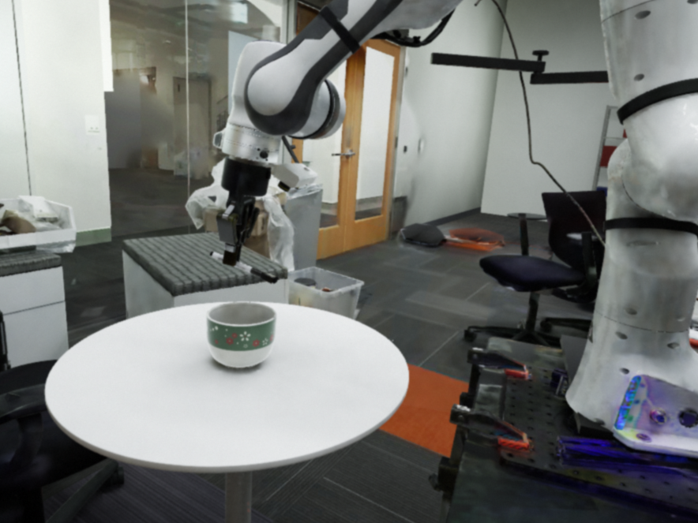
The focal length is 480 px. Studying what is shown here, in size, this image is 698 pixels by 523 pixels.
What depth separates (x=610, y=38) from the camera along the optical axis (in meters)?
0.570

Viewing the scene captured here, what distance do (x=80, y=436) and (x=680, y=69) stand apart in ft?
2.745

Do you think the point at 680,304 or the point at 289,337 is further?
the point at 289,337

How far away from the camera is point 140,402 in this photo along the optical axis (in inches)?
28.04

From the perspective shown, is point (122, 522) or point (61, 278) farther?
point (61, 278)

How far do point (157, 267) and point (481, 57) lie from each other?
1415 mm

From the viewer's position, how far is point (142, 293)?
6.859 ft

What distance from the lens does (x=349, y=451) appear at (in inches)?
71.02

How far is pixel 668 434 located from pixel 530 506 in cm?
21.3

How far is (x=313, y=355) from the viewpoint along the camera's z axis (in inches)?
35.70

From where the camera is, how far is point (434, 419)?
2.048 meters

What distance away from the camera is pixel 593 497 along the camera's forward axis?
0.571 m

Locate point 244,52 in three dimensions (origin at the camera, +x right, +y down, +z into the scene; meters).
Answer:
(-0.156, -0.312, 0.711)

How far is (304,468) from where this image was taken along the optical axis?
5.564 ft

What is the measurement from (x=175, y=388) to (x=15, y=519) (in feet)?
1.894

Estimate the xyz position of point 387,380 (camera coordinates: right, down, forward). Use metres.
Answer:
(0.065, 0.203, 0.831)

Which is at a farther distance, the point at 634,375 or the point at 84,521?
the point at 84,521

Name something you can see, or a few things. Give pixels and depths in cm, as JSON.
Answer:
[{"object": "mug", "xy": [234, 330], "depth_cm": 78.6}, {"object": "chair", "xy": [586, 253], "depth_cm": 229.4}]
